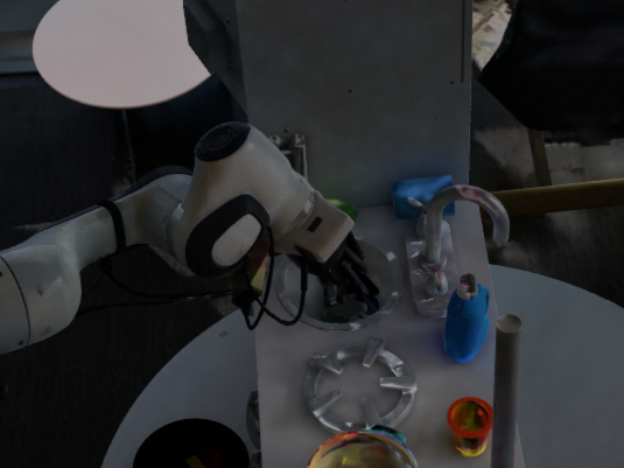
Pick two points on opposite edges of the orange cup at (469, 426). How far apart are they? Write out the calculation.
Actual size: about 7.0 cm
Opposite edges: (469, 397), (469, 456)
Size in the image = 456 - 397 = 59 px
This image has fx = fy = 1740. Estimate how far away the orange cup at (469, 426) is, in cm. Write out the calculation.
Depth = focal length * actual size / size in the image = 1740 * 7.0 / 59 = 206.4 cm
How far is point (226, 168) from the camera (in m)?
2.01
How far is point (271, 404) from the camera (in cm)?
211.1
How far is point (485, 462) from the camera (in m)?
2.03
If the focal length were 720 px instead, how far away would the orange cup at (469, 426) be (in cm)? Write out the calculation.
Depth = focal length * actual size / size in the image = 720 * 7.0 / 59 = 85.4 cm
